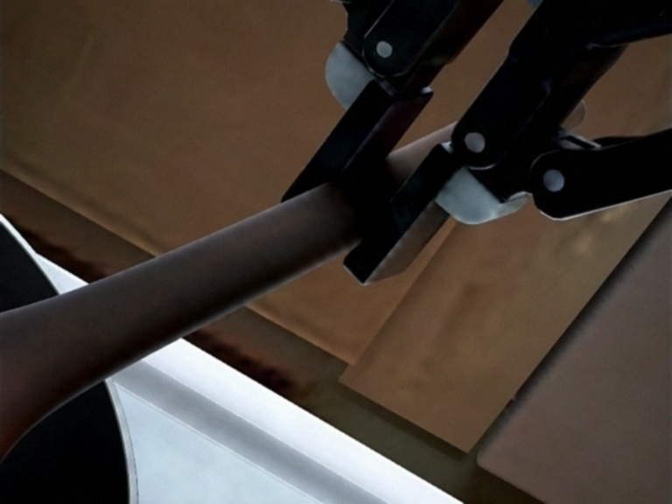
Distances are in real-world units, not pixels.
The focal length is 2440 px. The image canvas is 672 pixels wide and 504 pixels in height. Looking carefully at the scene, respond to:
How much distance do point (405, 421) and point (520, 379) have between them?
0.11m

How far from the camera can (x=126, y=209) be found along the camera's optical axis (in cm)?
191.4

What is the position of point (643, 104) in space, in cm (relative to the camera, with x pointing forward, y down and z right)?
(181.2, -11.0, 22.9)

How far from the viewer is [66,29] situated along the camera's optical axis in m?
1.84

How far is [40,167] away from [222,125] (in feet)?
0.51

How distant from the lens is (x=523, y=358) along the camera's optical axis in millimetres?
1961

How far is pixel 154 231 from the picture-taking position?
1.92 meters

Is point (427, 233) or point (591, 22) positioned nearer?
point (591, 22)

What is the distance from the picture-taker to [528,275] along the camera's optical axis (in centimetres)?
191.6

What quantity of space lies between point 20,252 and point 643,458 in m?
1.45

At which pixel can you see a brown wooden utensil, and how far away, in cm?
(321, 225), 51.8 cm

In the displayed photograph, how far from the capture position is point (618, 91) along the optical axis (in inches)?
71.29

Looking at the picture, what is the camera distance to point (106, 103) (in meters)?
1.87

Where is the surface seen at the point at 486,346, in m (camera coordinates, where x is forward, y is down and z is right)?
(1.962, 0.076, 0.121)

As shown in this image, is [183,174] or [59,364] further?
[183,174]

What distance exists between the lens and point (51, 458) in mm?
543

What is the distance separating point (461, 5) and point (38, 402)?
0.438ft

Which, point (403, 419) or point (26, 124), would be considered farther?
point (403, 419)
